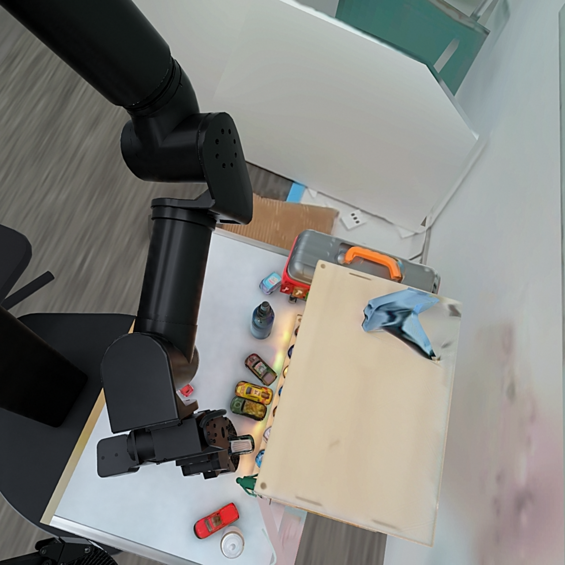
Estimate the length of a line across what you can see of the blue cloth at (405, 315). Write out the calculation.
Actual size ~ 7.5 cm
Endpoints: (398, 338), (415, 289)
Size in pixels = sqrt((415 - 398)**2 + (338 - 289)**2) = 52 px
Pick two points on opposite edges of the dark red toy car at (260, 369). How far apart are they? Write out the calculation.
Actual size ~ 6.6 cm
Endpoints: (247, 356), (273, 382)
Size in pixels = sqrt((273 - 247)**2 + (382 - 356)**2) = 37 px
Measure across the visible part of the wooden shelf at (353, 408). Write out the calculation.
Actual size ~ 33.0 cm
Endpoints: (340, 521), (370, 274)
Size in pixels = sqrt((370 - 340)**2 + (521 - 274)**2) = 249 px
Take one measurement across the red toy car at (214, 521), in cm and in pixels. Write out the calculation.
Actual size ~ 7.4 cm
Endpoints: (194, 533), (236, 509)
Size in pixels = sqrt((236 - 194)**2 + (533 - 509)**2) = 48 px
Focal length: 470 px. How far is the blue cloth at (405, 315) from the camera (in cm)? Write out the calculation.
Distance = focal length * actual size / size in pixels = 470 * 7.5 / 52 = 67.8 cm
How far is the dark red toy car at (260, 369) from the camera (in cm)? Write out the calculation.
Distance = focal length * actual size / size in pixels = 470 * 6.6 / 37 = 83.8 cm
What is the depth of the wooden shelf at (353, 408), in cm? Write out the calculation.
Distance = focal length * actual size / size in pixels = 470 * 33.0 / 249 = 62.3 cm
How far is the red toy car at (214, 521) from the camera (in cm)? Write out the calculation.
Distance = focal length * actual size / size in pixels = 470 * 7.4 / 48 = 72.5 cm
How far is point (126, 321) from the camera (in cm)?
133.6
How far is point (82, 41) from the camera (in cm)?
40.1
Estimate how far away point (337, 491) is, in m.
0.57
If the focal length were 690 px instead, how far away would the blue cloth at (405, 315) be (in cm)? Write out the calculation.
Distance = focal length * actual size / size in pixels = 690 * 7.5 / 52 = 99.5 cm
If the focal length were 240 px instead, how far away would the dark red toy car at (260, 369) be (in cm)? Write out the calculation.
Distance = focal length * actual size / size in pixels = 240 * 6.6 / 37 = 42.8 cm
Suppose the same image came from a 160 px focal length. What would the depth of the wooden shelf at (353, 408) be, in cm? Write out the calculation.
Distance = focal length * actual size / size in pixels = 160 * 33.0 / 249 = 21.2 cm
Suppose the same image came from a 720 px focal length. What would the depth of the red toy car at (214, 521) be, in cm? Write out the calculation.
Distance = focal length * actual size / size in pixels = 720 * 7.4 / 48 = 111.0 cm
